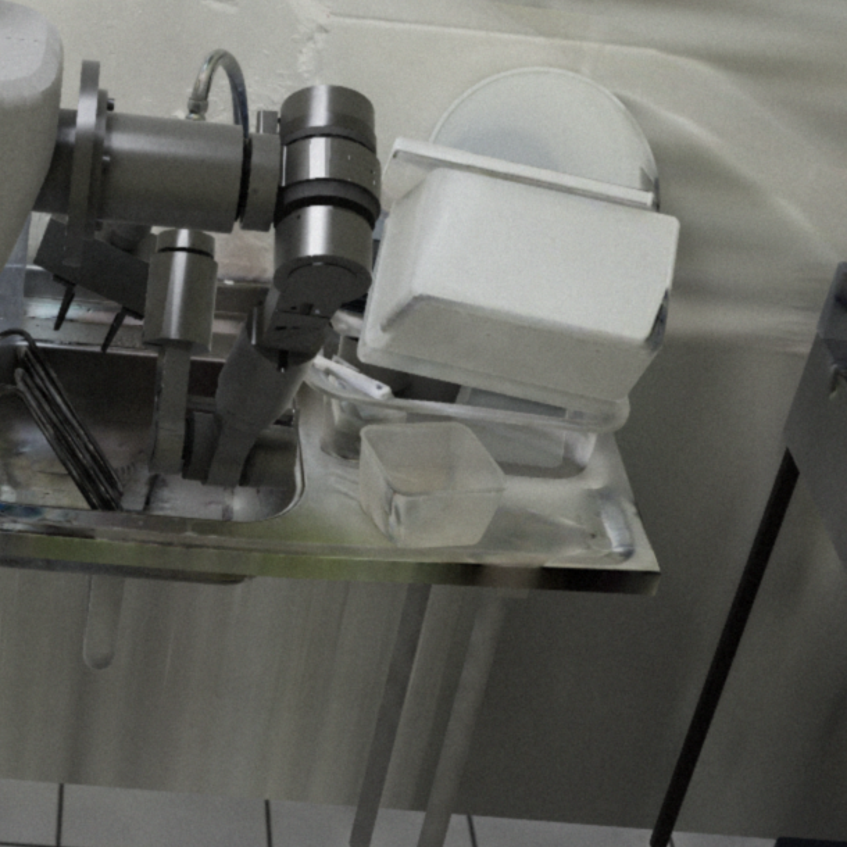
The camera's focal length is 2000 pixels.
Question: need distance the translucent plastic box located at (415,503) to the translucent plastic tub located at (497,382)
Answer: 0.23 meters

Question: Quick one: is the translucent plastic box located at (415,503) under 0.09 meters wide? Return a boolean.
Answer: false

Question: Based on this photo, what's the distance between the metal tap located at (236,75) and the metal heating element located at (74,431)?
Answer: 0.46 meters

